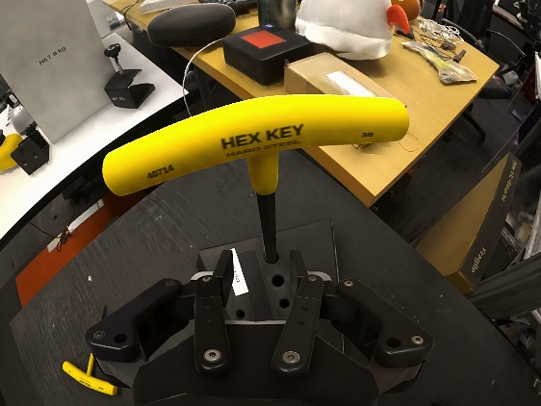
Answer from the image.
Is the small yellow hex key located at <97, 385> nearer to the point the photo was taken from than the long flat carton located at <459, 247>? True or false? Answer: True
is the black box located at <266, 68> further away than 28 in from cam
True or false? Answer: False
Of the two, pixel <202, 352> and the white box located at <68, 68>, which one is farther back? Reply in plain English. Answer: Ranking pixel <202, 352> and the white box located at <68, 68> by depth, the farther comes out as the white box located at <68, 68>.
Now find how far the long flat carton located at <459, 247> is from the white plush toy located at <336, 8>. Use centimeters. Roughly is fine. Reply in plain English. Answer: distance from the white plush toy located at <336, 8> to the long flat carton located at <459, 247> is roughly 46 cm
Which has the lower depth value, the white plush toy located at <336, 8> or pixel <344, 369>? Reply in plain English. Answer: Out of the white plush toy located at <336, 8> and pixel <344, 369>, closest to the camera is pixel <344, 369>.
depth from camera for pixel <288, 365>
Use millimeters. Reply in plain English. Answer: The estimated depth of pixel <288, 365> from the camera is 70 mm.
